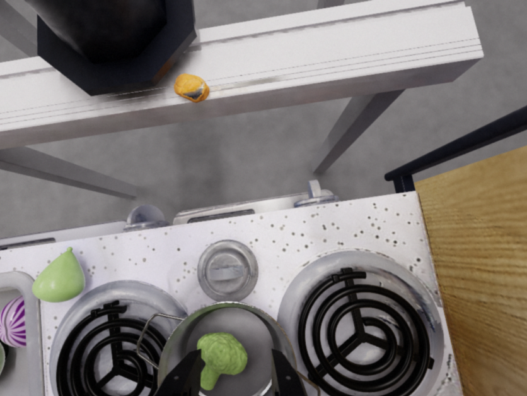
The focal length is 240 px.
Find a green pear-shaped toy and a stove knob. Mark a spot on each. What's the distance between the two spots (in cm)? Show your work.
Green pear-shaped toy: at (53, 288), depth: about 19.1 cm
Stove knob: at (228, 276), depth: about 20.0 cm
Gap in the image plane: about 13.8 cm
Depth gap = 20.0 - 19.1 = 0.9 cm
Distance = sqrt(gap in the image plane^2 + depth gap^2) = sqrt(13.8^2 + 0.9^2) = 13.8 cm
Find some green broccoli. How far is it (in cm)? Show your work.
Location: (228, 352)
Edge pixels: (205, 362), (247, 358)
Apparent size = sqrt((247 - 205)^2 + (362 - 358)^2) = 42 px
Actual size: about 3.2 cm
Depth = focal length * actual size / apparent size = 240 * 3.2 / 42 = 18.3 cm
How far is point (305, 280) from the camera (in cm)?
20.7
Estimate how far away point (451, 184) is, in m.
0.174
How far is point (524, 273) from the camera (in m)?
0.133
